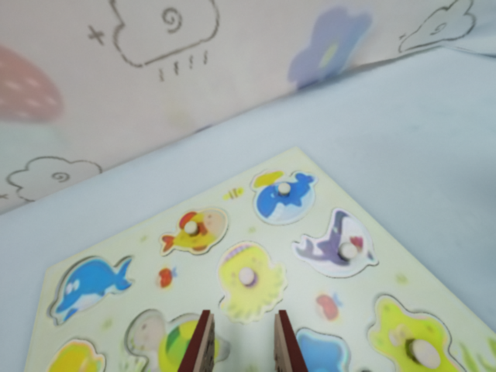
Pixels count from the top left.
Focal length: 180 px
Query: State whether the cream ocean puzzle board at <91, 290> appears left or right of the gripper.
Result: left
Query: Forward gap along the gripper's pointing direction between gripper tips and the cream ocean puzzle board in centimeters?
Result: 7.4
Query: Point <70, 329>, left of the hand or right of it?
Result: left
Query: Advance the TCP 6.6 cm along its approach direction: would it remain short of point <163, 353>? Return a boolean.
Result: False
